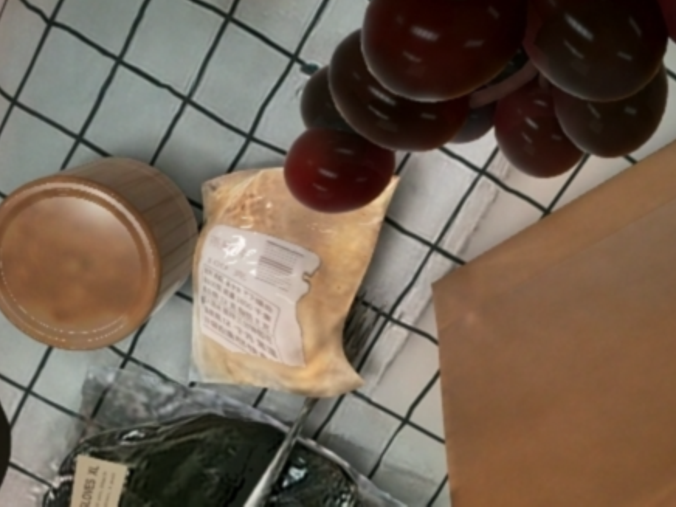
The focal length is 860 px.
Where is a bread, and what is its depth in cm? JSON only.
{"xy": [279, 296], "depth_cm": 41.0}
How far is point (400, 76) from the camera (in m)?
0.119
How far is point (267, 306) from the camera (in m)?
0.411
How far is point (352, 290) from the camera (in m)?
0.438
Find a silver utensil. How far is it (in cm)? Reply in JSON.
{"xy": [262, 482], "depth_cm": 46.1}
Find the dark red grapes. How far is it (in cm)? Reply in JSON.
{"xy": [521, 56], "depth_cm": 13.8}
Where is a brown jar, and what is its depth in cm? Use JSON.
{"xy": [100, 230], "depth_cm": 39.6}
